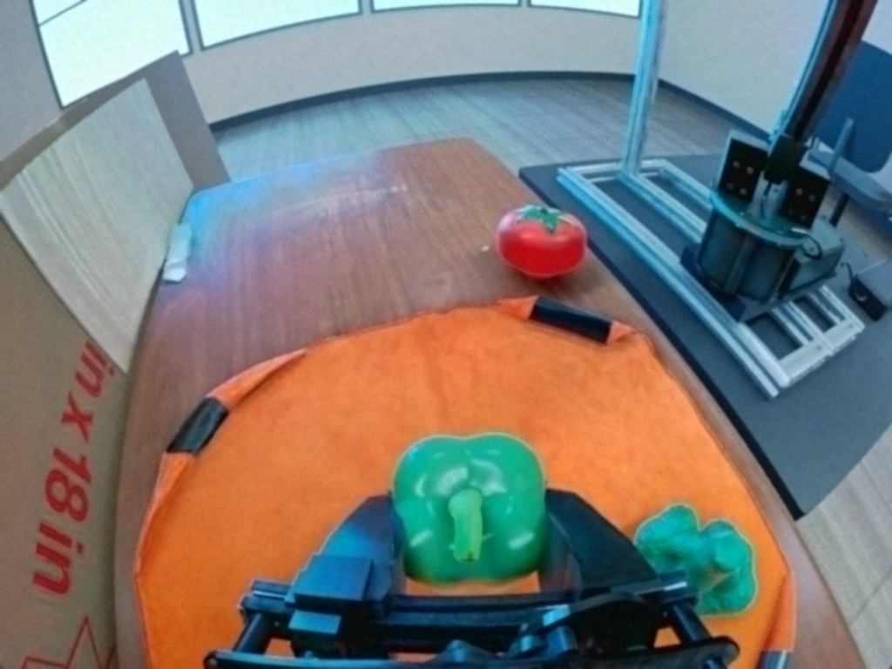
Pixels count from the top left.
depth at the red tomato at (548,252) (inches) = 9.7
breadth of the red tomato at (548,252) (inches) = 2.2
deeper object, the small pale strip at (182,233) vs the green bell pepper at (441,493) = small pale strip
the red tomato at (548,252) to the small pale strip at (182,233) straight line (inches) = 13.2
